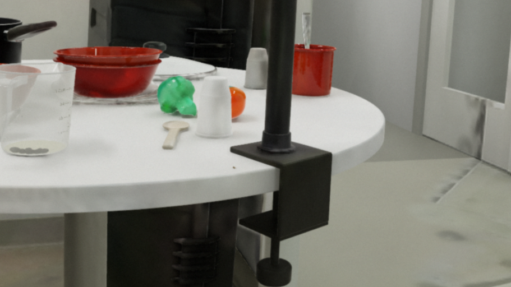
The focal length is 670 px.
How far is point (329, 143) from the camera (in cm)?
79.0
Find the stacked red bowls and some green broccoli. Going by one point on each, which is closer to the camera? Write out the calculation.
Stacked red bowls: pixel (96, 52), depth ≈ 108.6 cm
Green broccoli: pixel (173, 99), depth ≈ 90.5 cm
Compare the depths: 90.5 < 108.6
Answer: green broccoli
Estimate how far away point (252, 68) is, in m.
1.163
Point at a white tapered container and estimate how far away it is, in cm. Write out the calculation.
Position in the image: (214, 100)
Opposite edges: (213, 75), (213, 139)
Span in pixels = 139 − 75 = 64 px
Real span ≈ 7.5 cm
Distance = focal length × real span / span in pixels = 670 × 7.5 / 64 = 78.5 cm
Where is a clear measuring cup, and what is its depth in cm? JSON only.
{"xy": [43, 89], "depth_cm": 66.3}
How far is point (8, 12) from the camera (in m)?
2.135
